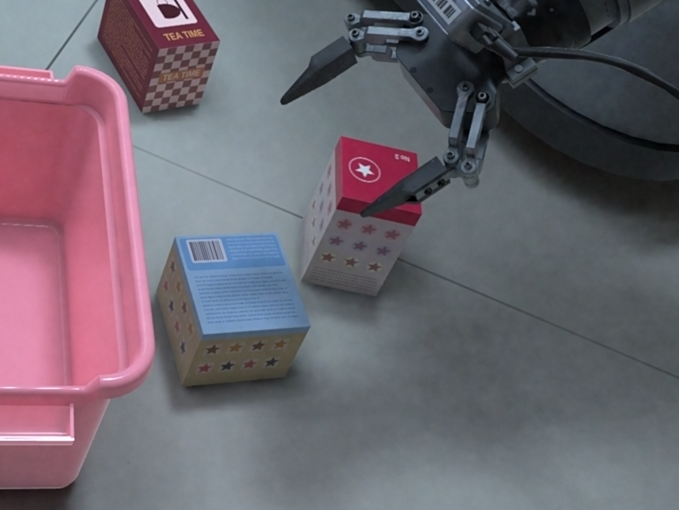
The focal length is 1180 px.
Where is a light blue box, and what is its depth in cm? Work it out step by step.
Position in the image: (252, 291)
Edges: (226, 234), (240, 380)
Apparent size = √((240 − 226)² + (380 − 234)²) = 147 px
True size ≈ 11.2 cm
Depth = focal length × true size ÷ apparent size = 1180 × 11.2 ÷ 147 = 89.9 cm
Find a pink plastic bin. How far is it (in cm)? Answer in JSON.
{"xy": [14, 162], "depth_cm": 90.0}
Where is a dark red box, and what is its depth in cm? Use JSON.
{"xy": [164, 63], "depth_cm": 103.7}
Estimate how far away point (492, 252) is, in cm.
108.5
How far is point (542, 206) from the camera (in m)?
1.148
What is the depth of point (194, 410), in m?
0.881
